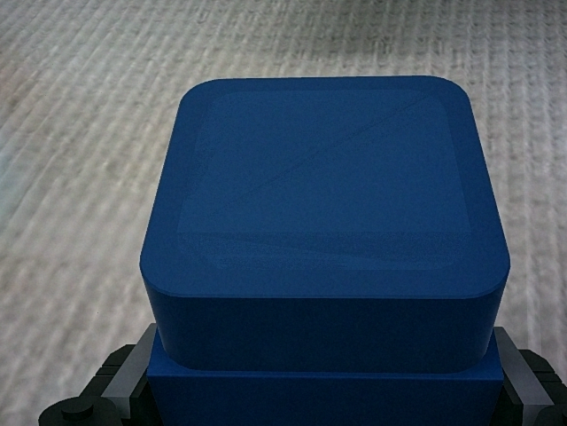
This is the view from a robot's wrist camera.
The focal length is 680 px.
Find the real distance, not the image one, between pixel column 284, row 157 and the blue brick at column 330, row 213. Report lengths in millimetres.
17 millimetres
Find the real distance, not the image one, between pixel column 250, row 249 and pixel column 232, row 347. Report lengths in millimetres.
17 millimetres
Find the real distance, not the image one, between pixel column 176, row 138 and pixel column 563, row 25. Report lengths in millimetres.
241 millimetres
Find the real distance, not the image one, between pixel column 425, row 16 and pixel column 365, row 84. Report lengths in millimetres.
204 millimetres
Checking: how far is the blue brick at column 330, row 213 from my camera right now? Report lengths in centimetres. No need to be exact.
12 centimetres
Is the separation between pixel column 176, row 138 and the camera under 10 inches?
Yes
